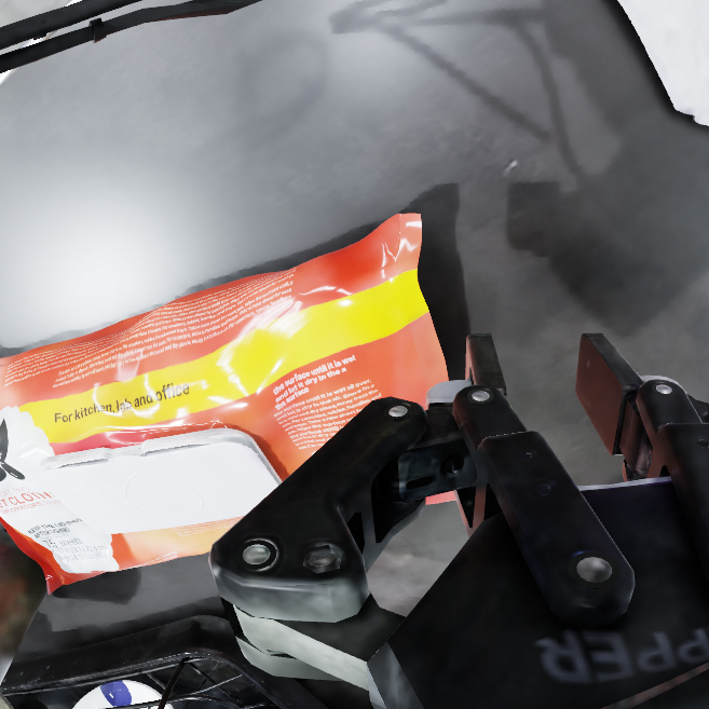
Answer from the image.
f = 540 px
Query: How long would a straight line from pixel 177,307 to the white tissue at pixel 693,25 be?
Result: 30 cm
Query: How far back from the lens is pixel 605,291?
Result: 27 cm
Query: Find the depth of pixel 465,567.
Result: 8 cm
Query: For this image, is pixel 177,307 less than 40 cm away from the camera? Answer yes or no.
Result: Yes
